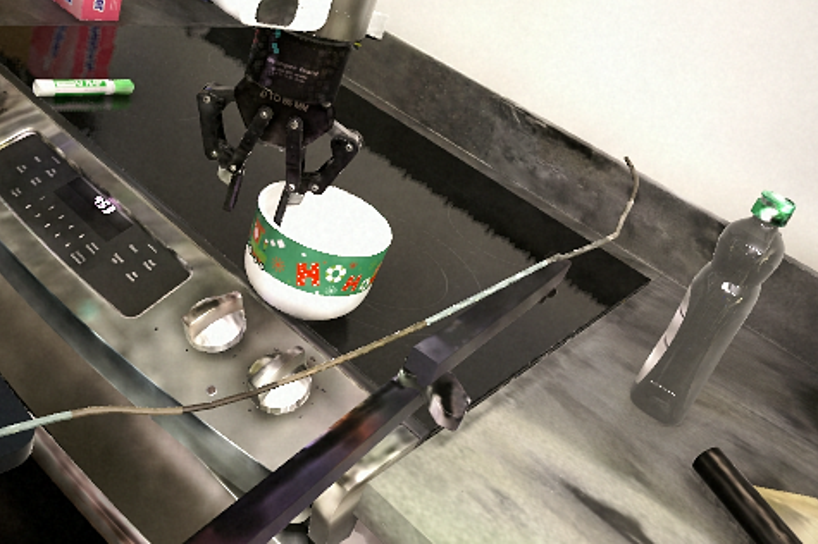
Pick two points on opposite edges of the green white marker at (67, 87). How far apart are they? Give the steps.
Actual size ~ 9.3 cm
Endpoints: (32, 87), (114, 87)
Size in pixels = 114 - 32 = 82 px
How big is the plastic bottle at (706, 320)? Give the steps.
Actual size ~ 21.0 cm
Endpoints: (649, 415), (766, 222)
Size in pixels = sqrt((766 - 649)**2 + (415 - 222)**2) = 226 px
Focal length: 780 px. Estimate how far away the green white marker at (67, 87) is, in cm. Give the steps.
Distance from the camera = focal length * actual size / size in pixels = 780 * 9.3 / 82 = 88.5 cm
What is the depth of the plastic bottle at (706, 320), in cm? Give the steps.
Distance from the camera = focal length * actual size / size in pixels = 780 * 21.0 / 226 = 72.5 cm
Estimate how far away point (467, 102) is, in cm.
118.6
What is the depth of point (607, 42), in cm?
106.2
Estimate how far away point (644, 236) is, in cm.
105.8
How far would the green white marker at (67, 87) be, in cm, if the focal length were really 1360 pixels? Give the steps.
Distance from the camera = focal length * actual size / size in pixels = 1360 * 9.3 / 82 = 154.2 cm
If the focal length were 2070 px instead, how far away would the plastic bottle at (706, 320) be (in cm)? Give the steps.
Distance from the camera = focal length * actual size / size in pixels = 2070 * 21.0 / 226 = 192.3 cm
